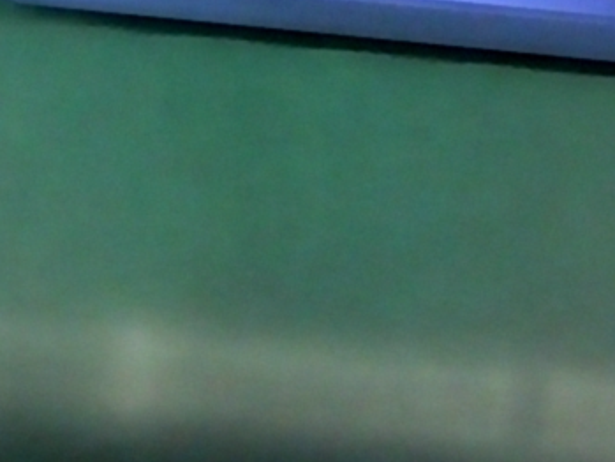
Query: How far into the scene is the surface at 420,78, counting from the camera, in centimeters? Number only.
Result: 15.1
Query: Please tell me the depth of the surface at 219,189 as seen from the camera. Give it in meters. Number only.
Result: 0.158
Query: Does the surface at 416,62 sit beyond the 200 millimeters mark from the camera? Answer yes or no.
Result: no
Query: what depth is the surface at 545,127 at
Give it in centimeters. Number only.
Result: 14.3
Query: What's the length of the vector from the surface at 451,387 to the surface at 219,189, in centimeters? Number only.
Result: 5.8
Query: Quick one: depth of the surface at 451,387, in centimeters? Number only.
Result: 13.8
